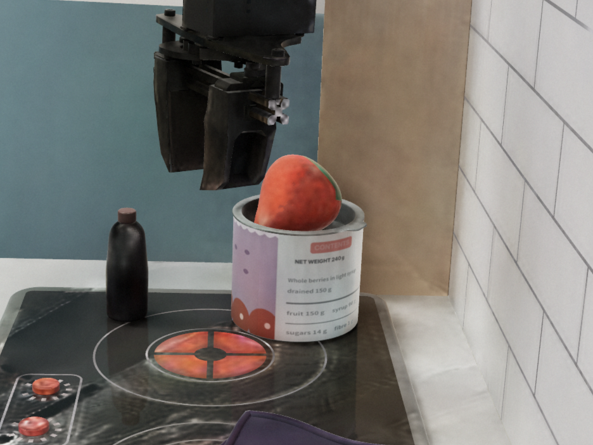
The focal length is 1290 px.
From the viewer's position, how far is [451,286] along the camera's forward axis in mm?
684

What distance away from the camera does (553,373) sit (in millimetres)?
473

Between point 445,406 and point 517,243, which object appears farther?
point 445,406

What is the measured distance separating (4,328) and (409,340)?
195 mm

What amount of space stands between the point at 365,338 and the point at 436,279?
81 millimetres

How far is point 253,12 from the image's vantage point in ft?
1.755

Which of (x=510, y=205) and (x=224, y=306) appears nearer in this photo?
(x=510, y=205)

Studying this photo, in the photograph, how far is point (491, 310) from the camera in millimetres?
582

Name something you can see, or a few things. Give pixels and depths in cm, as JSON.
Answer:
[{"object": "can", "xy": [322, 296], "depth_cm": 61.0}, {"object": "dark bottle", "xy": [125, 292], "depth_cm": 62.4}]

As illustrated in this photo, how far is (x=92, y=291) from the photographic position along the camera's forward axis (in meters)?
0.668

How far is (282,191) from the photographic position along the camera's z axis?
609mm

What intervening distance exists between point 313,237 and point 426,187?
0.098 metres

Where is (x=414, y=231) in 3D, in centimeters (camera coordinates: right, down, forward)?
(6.2, 0.5, 67.9)

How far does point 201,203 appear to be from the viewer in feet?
2.474

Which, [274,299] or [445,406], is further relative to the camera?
[274,299]

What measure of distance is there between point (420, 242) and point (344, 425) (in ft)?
0.545

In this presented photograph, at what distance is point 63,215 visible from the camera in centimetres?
75.2

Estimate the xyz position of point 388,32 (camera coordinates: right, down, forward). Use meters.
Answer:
(0.046, -0.095, 0.645)
